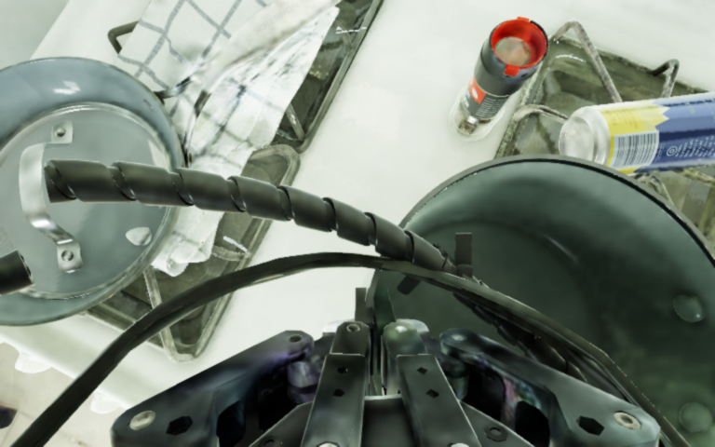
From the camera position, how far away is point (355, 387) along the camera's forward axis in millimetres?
91

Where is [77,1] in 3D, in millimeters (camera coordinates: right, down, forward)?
(-285, -226, 384)

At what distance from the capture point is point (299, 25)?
26.2 cm

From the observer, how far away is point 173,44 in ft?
1.132

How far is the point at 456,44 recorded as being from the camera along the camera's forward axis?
15.14 inches

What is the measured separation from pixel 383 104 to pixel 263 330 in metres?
0.242

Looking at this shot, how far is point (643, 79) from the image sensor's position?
0.375 metres

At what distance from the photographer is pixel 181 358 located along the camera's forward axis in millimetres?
307

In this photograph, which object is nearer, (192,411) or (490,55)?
(192,411)

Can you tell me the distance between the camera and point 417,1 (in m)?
0.394

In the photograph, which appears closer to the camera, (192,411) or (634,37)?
(192,411)

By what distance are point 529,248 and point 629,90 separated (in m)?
0.259

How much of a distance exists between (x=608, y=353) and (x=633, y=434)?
17.6 cm

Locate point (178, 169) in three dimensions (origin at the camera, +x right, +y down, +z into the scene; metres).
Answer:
(-0.054, -0.016, 0.113)

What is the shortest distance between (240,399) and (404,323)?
2.27 inches

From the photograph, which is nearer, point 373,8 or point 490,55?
point 490,55

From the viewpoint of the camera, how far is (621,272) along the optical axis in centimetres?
21.8
